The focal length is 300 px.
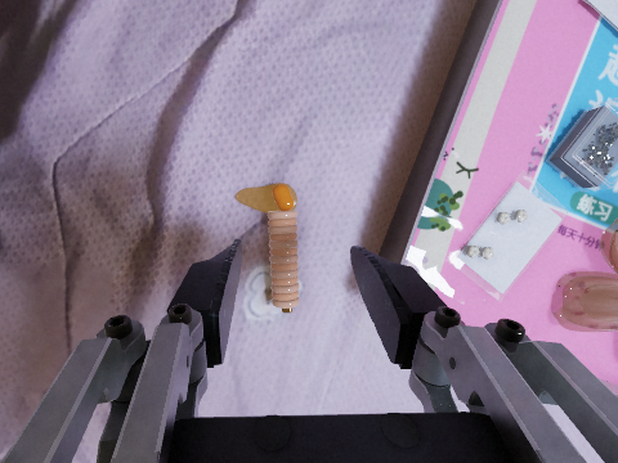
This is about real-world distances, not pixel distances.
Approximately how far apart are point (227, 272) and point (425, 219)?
0.497 feet

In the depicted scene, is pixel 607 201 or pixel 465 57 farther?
pixel 607 201

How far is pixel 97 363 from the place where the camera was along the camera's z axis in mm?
47

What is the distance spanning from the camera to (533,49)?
21.0 cm

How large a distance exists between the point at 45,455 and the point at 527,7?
0.989 ft

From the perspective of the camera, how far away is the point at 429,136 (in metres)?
0.199

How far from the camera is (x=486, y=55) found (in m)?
0.206

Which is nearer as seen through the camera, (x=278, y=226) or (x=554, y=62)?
(x=278, y=226)

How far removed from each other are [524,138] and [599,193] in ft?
0.209

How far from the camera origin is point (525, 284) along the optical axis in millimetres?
214

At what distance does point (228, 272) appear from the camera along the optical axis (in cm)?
9.4

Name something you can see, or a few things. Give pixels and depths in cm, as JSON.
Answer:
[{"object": "orange ribbed hair clip", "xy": [276, 207], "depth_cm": 18.0}, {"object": "shallow open box", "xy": [474, 37], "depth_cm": 18.3}, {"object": "small gray case", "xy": [601, 153], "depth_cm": 19.7}, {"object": "brown bow hair clip", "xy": [600, 296], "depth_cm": 20.5}]

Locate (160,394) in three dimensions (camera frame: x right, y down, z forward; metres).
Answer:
(-0.023, 0.025, 0.043)

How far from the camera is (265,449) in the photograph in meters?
0.044

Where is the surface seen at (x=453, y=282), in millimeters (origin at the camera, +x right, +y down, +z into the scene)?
(94, 34, 208)

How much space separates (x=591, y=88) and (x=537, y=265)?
0.123 metres

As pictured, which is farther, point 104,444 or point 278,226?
point 278,226

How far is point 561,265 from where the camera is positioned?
0.711 feet
